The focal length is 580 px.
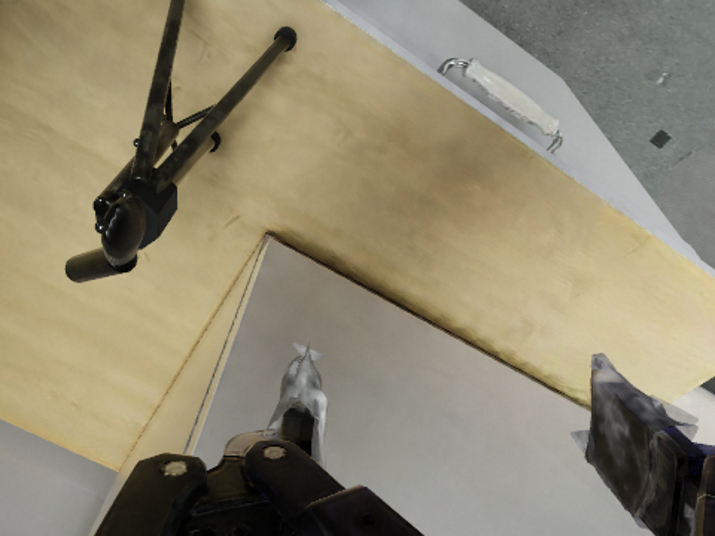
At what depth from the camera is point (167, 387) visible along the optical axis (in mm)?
653

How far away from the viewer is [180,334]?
0.603m

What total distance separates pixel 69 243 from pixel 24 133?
11.3cm

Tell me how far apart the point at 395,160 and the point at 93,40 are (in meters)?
0.254

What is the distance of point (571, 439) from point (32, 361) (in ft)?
1.888

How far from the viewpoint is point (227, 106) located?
0.342m

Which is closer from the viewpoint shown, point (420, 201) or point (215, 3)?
point (215, 3)

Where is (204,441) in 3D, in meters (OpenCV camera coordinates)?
(-0.082, 0.093, 0.304)

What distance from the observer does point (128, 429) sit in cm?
70.3

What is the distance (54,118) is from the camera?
470mm

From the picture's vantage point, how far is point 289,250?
473 mm

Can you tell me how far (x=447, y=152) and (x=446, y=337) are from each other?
0.521 ft

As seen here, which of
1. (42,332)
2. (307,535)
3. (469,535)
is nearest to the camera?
(307,535)

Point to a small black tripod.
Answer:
(124, 207)

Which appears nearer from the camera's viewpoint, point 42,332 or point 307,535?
point 307,535

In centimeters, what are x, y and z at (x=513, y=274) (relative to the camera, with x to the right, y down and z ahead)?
(14.0, 0.6, 53.3)

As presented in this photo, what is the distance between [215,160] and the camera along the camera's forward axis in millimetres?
484

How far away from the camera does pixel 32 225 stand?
535mm
